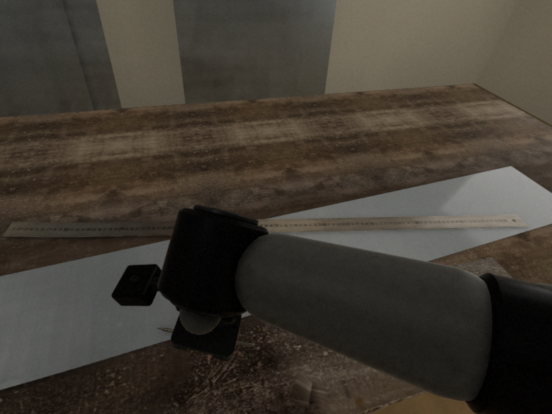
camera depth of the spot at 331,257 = 16.7 cm
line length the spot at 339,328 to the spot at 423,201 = 65.0 cm
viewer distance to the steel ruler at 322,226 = 63.4 cm
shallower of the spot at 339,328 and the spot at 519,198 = the spot at 339,328
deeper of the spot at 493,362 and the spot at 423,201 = the spot at 423,201
